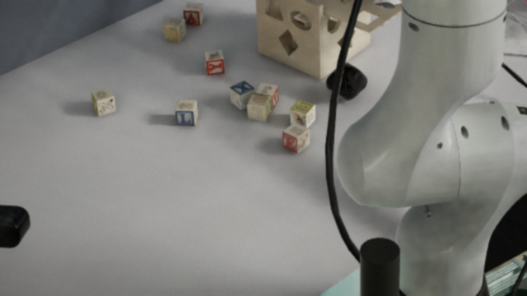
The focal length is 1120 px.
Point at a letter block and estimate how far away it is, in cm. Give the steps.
Location: (305, 118)
Opposite edges: (289, 110), (315, 117)
Size in the image = √((315 - 289)² + (117 - 110)²) = 27 px
Actual size ≈ 4.5 cm
Depth = focal length · actual size / size in the image = 1120 · 4.5 / 27 = 186.7 cm
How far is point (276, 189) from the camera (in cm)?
165.8
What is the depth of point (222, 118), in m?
1.804
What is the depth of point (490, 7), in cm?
114.1
